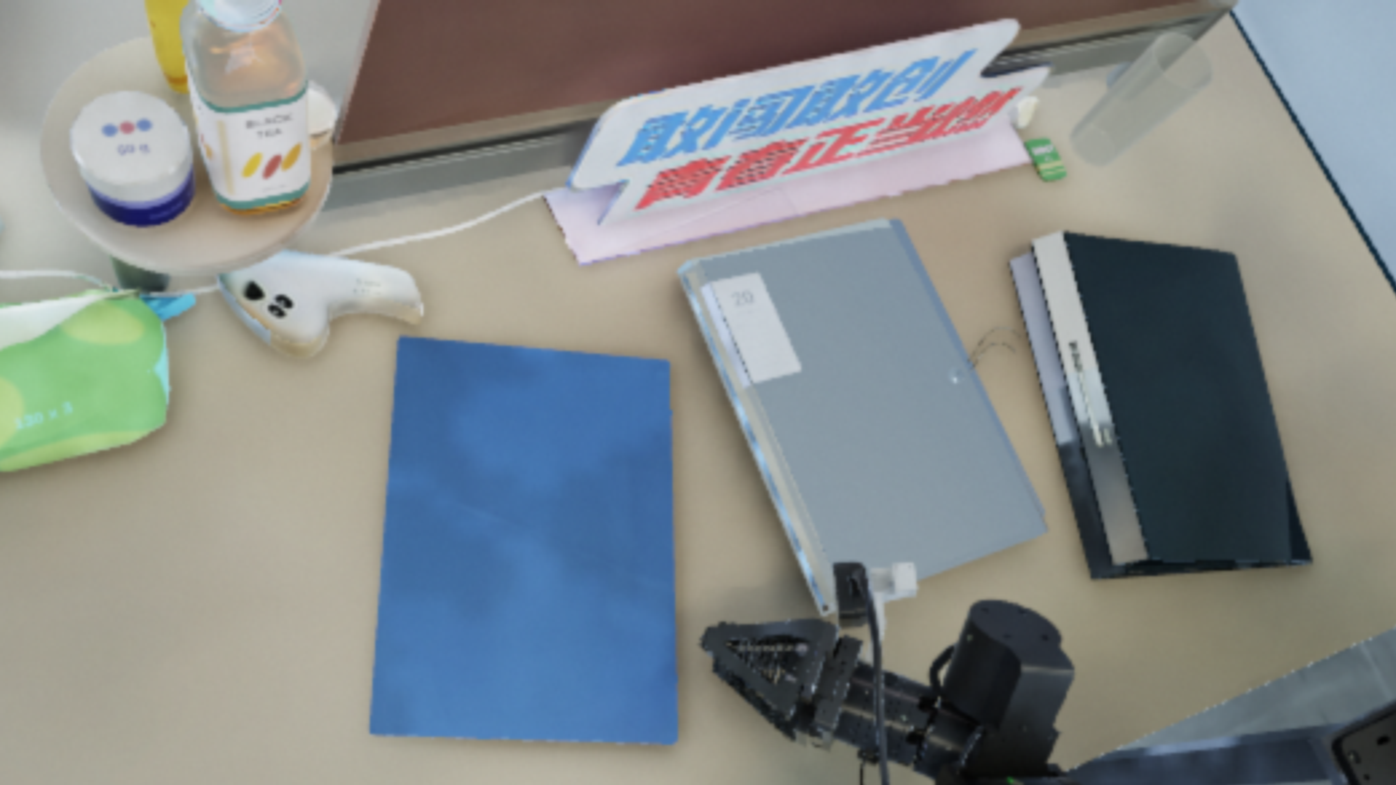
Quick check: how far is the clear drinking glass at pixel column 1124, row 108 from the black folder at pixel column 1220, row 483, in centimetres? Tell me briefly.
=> Just about 36 centimeters.
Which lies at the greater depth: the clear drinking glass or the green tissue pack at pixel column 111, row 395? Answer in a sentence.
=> The clear drinking glass is more distant.
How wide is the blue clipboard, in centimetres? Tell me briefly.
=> Maybe 23 centimeters.
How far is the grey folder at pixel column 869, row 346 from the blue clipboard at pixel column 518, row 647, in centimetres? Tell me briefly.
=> Looks like 40 centimeters.
